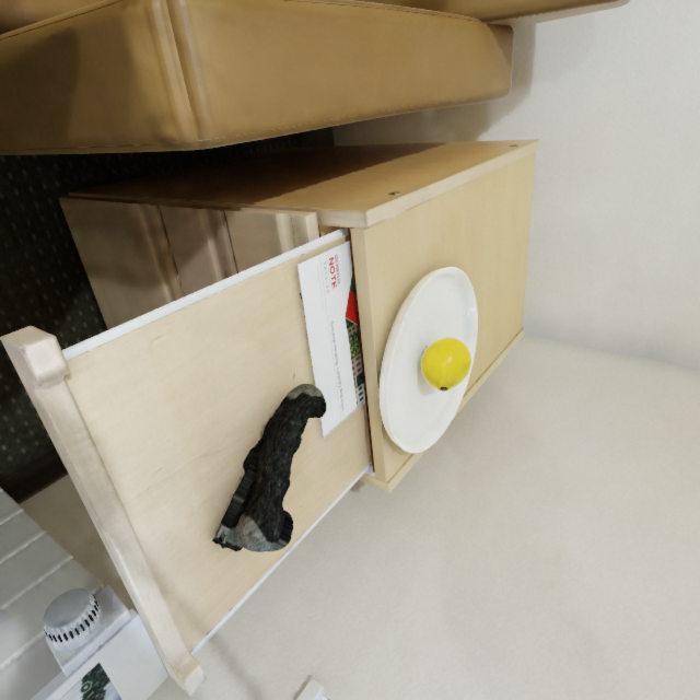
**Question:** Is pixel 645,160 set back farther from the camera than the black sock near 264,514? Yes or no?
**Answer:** Yes

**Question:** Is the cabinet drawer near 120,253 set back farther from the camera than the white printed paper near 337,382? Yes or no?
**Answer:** Yes

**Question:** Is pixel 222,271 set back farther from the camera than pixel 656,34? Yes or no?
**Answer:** No

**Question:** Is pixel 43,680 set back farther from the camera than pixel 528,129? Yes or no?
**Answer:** No

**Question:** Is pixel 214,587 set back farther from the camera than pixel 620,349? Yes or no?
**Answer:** No

